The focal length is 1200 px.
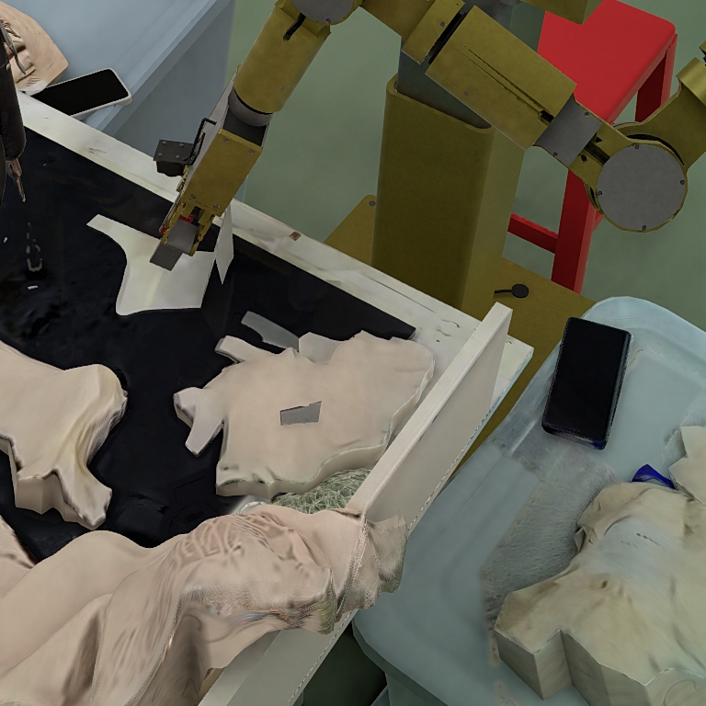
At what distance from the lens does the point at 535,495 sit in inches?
48.82

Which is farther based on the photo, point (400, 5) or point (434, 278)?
point (434, 278)

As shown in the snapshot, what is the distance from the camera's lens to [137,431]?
43.51 inches

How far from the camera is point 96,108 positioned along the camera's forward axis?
61.32 inches

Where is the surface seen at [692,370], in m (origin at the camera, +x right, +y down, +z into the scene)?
(0.381, 0.019, 1.351)

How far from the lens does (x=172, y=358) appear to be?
1158mm

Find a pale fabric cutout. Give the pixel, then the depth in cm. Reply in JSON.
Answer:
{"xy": [181, 280], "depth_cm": 121.7}

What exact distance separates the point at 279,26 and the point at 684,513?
623 mm

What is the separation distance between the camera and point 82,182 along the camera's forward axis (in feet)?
4.262

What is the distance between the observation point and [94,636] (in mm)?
864

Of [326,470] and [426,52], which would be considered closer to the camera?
[426,52]

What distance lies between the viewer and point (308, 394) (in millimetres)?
1118

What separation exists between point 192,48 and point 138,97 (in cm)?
18.4

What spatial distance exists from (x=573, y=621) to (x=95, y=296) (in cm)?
55.7

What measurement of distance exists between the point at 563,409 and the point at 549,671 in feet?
1.014

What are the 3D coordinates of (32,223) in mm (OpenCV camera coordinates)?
(-335, -135, 1258)

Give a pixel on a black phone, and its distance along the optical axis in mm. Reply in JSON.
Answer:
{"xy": [597, 399], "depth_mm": 1302}

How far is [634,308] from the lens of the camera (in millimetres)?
1396

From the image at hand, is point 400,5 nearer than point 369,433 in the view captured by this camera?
Yes

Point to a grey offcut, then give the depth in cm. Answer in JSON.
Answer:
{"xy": [258, 324], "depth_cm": 118.7}
